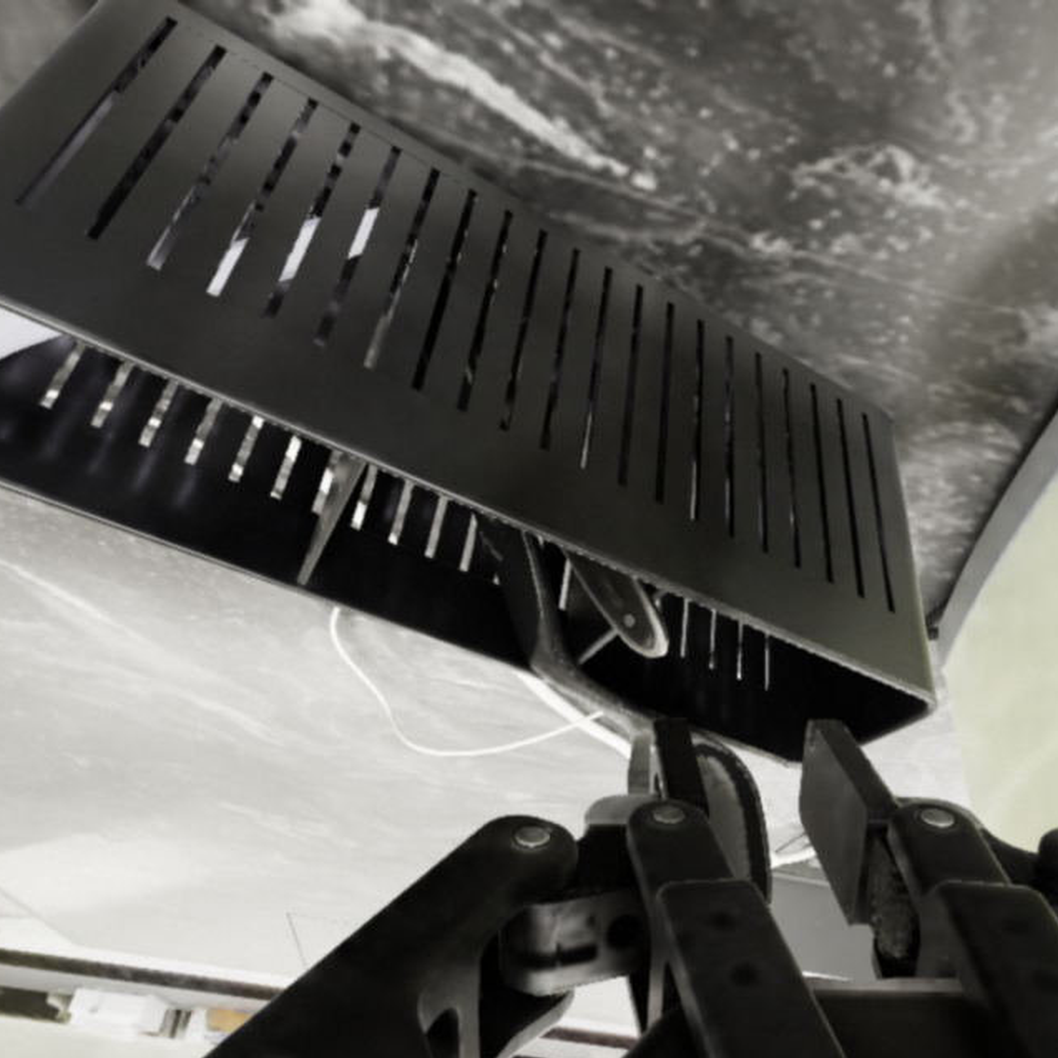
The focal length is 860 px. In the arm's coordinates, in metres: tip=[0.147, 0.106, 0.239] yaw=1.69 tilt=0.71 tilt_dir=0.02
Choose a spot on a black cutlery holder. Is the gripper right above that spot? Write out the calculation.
Black cutlery holder: at (2, 221)
Going straight down, the gripper lands at: (748, 269)
Gap right in the picture ≈ -0.145 m
Gap up in the picture ≈ 0.063 m
Picture right, in the arm's axes = (cos(yaw), sin(yaw)) = (cos(1.69), sin(1.69)) = (-0.119, 0.993)
Picture up, in the arm's axes = (-sin(yaw), cos(yaw)) = (-0.993, -0.119)
Move = gap right · picture right + gap up · picture up = -0.145 · (-0.119, 0.993) + 0.063 · (-0.993, -0.119) = (-0.045, -0.151) m
New position = tip + move = (0.147, 0.106) + (-0.045, -0.151) = (0.102, -0.045) m
Length of the move = √((-0.045)² + (-0.151)²) = 0.158 m
Lined up (within 0.02 m)? 0.158 ≥ 0.02, so no
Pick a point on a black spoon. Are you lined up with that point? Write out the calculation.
Black spoon: at (515, 573)
Going straight down, the gripper lands at: (748, 269)
Gap right in the picture ≈ -0.057 m
Gap up in the picture ≈ -0.034 m
Picture right, in the arm's axes = (cos(yaw), sin(yaw)) = (cos(1.69), sin(1.69)) = (-0.119, 0.993)
Picture up, in the arm's axes = (-sin(yaw), cos(yaw)) = (-0.993, -0.119)
Move = gap right · picture right + gap up · picture up = -0.057 · (-0.119, 0.993) + (-0.034) · (-0.993, -0.119) = (0.041, -0.053) m
New position = tip + move = (0.147, 0.106) + (0.041, -0.053) = (0.188, 0.053) m
Length of the move = √(0.041² + (-0.053)²) = 0.067 m
Lined up (within 0.02 m)? 0.067 ≥ 0.02, so no
